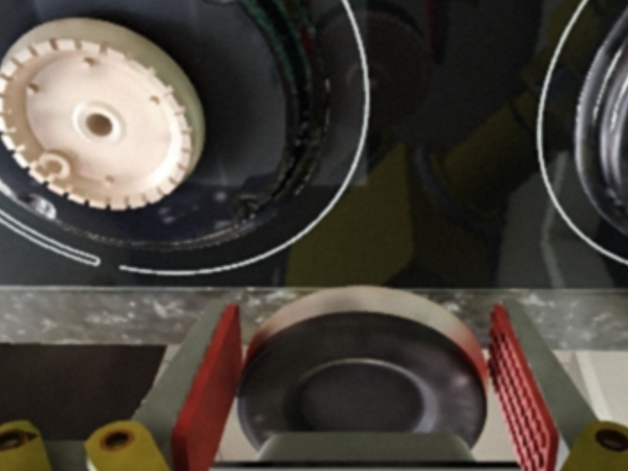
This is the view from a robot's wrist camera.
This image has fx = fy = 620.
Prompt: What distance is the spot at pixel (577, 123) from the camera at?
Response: 0.241 m

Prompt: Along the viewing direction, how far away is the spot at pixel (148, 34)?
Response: 0.221 m

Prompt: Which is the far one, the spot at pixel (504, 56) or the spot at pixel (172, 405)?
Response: The spot at pixel (504, 56)

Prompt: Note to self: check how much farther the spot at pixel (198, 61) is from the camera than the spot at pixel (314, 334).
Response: 0.071 m

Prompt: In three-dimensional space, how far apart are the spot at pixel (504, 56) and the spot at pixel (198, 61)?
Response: 0.112 m

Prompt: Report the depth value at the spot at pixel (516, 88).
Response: 0.237 m

